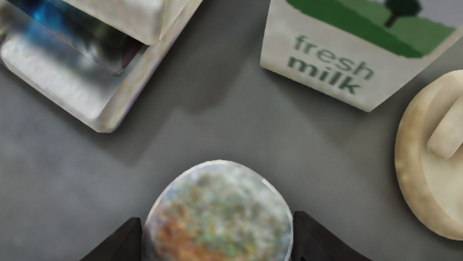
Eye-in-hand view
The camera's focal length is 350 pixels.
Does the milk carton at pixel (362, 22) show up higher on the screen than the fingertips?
yes
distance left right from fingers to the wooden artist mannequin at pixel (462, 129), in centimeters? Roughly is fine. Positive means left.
-9
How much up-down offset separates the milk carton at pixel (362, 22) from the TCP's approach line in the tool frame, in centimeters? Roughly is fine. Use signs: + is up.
6
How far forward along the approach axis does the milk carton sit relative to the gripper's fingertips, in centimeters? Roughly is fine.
1
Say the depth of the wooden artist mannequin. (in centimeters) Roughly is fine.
11
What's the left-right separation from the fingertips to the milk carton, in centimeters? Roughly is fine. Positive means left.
-4
